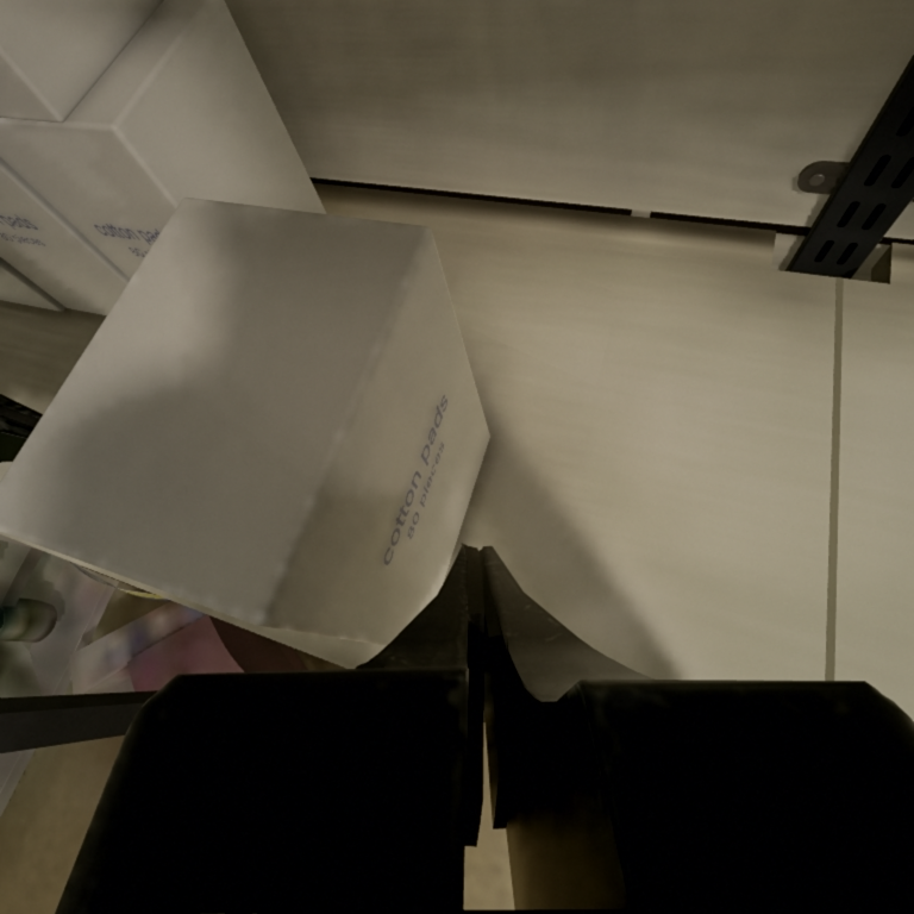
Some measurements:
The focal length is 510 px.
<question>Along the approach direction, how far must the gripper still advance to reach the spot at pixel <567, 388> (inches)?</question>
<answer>Around 5.5 in</answer>
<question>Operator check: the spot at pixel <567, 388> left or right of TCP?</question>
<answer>Right</answer>
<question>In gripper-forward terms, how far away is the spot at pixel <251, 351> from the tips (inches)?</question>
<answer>Around 1.4 in</answer>
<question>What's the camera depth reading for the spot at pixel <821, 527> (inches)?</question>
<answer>Around 9.1 in</answer>
